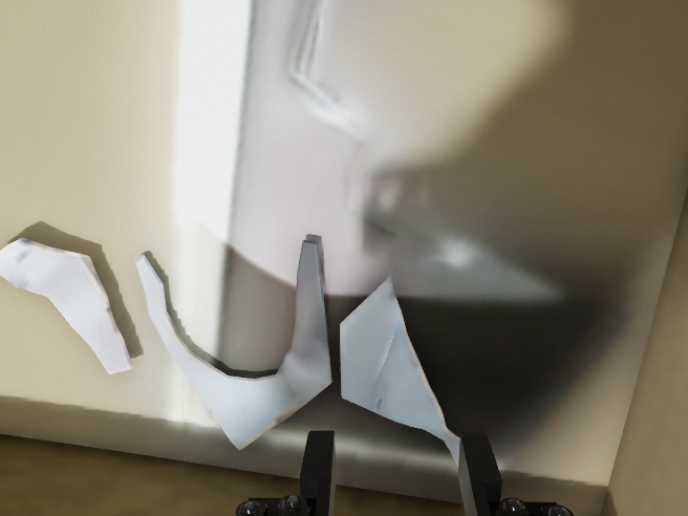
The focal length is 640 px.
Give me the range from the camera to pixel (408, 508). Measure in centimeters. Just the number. 29.5
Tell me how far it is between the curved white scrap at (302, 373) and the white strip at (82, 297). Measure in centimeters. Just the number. 10.1
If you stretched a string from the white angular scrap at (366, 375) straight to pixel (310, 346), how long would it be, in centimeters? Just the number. 2.8
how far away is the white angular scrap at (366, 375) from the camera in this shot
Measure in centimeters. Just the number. 28.3
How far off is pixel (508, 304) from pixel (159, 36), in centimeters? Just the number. 18.2
